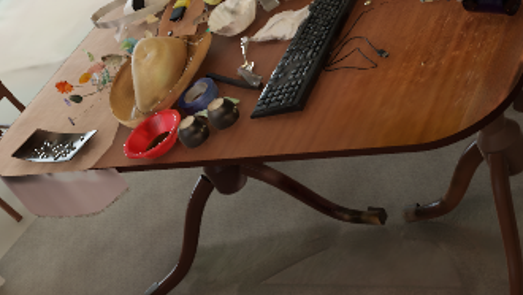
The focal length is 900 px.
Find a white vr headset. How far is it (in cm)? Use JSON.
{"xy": [138, 7], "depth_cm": 255.3}
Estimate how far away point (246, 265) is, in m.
2.85
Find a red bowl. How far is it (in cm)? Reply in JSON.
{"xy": [146, 134], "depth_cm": 207.8}
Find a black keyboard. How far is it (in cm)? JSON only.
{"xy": [327, 19], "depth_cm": 211.2}
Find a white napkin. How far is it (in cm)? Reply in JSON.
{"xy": [287, 21], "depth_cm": 218.7}
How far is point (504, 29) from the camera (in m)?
1.80
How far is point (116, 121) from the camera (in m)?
2.24
